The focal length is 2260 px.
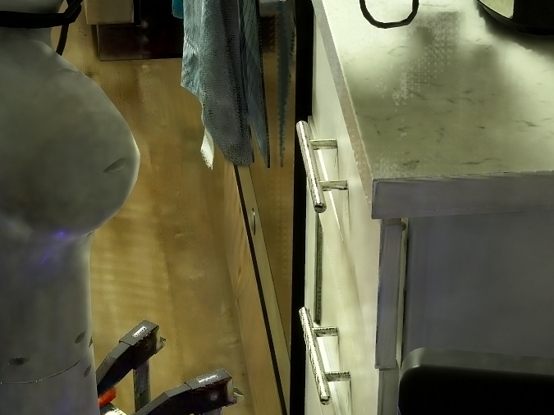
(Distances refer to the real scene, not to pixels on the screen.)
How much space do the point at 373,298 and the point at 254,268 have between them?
94.1cm

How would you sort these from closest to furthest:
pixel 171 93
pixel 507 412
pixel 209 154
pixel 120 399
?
pixel 507 412
pixel 209 154
pixel 120 399
pixel 171 93

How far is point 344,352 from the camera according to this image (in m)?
2.268

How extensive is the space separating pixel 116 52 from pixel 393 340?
6.492 ft

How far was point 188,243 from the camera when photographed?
342.2 cm

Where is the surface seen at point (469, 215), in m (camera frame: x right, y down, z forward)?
(0.164, 0.007, 1.919)

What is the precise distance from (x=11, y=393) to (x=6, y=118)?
24.3 centimetres

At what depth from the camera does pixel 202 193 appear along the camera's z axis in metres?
3.542

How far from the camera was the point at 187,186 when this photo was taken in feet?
11.672

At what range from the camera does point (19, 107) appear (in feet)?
4.797

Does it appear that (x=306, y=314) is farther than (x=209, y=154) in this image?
No

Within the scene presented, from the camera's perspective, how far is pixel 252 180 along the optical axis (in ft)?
9.492

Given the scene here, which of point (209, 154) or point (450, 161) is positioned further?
point (209, 154)

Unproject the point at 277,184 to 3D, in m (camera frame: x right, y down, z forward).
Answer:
(0.001, -0.027, 2.595)

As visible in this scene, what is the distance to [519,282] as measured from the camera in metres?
1.964

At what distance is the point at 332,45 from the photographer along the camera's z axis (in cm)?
206.8

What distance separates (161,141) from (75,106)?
7.259 ft

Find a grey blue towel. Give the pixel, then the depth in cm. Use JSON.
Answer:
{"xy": [233, 43], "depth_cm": 252.7}
